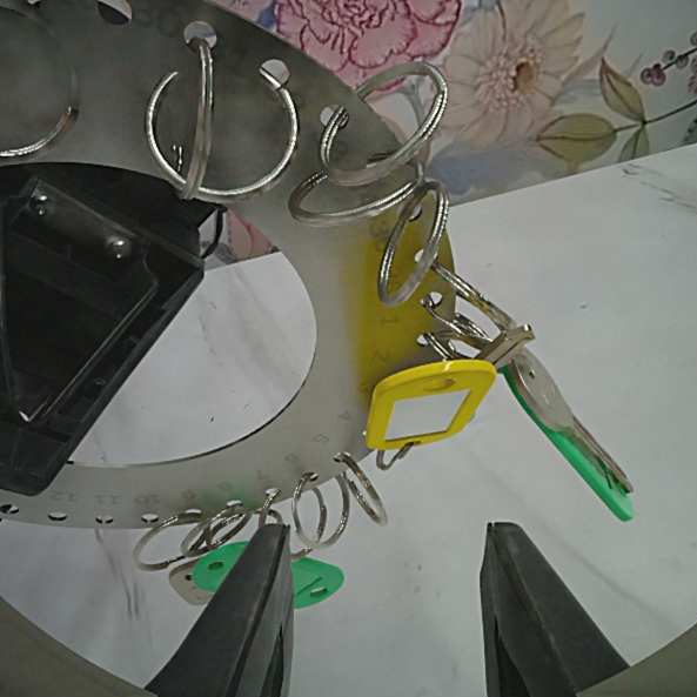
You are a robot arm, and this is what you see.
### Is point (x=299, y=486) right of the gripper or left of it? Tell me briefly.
Relative to my fingers, point (x=299, y=486) is on my left.

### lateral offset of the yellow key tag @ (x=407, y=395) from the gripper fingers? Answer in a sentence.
The horizontal offset in the image from the tool tip to the yellow key tag @ (x=407, y=395) is 4 mm to the right.

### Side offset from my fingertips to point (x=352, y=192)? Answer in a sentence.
Measured left/right from the fingertips, point (x=352, y=192) sits 6 mm to the left.

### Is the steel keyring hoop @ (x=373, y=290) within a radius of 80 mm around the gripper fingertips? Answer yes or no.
yes

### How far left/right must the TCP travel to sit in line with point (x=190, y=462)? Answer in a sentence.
The left/right displacement of point (x=190, y=462) relative to the tool tip is 44 mm to the left.

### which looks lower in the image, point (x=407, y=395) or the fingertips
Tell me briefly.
The fingertips are lower in the image.

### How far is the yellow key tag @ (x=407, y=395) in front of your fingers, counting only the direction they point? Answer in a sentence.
The gripper's remaining advance to be level with the yellow key tag @ (x=407, y=395) is 26 mm.

